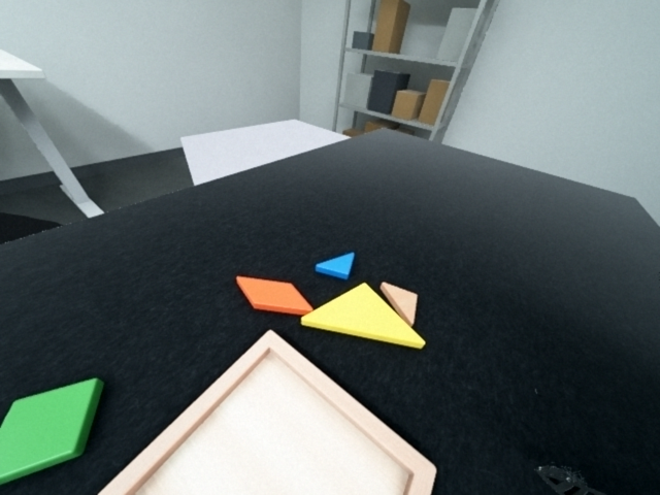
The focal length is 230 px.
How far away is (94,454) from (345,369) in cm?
14.0

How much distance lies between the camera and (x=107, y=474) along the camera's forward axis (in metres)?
0.111

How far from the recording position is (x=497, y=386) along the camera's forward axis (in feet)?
0.534

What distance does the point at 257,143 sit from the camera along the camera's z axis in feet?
2.557

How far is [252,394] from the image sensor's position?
0.139m

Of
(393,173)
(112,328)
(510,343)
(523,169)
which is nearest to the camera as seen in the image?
(112,328)

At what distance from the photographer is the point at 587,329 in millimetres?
210

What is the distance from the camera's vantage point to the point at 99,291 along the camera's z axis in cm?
18.5

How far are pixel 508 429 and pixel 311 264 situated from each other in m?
0.187

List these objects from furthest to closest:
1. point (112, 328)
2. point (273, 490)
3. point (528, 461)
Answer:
point (112, 328), point (528, 461), point (273, 490)

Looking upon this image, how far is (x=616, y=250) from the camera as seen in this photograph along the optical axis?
32.1 centimetres

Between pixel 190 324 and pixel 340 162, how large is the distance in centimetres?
39.0

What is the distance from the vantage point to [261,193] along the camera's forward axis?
1.088 feet

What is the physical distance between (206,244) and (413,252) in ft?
0.753

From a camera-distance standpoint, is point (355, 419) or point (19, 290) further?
point (19, 290)

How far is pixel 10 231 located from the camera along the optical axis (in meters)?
0.477

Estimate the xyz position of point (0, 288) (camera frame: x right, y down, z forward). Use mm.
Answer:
(-258, 32, 177)

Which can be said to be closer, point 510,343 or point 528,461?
point 528,461

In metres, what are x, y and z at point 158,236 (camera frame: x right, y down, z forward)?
(-0.182, -0.011, 0.240)

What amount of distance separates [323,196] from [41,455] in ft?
1.056

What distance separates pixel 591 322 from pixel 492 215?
0.189 meters

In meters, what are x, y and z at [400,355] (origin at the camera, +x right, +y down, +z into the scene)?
(0.054, 0.082, 0.172)

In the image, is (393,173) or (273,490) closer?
(273,490)
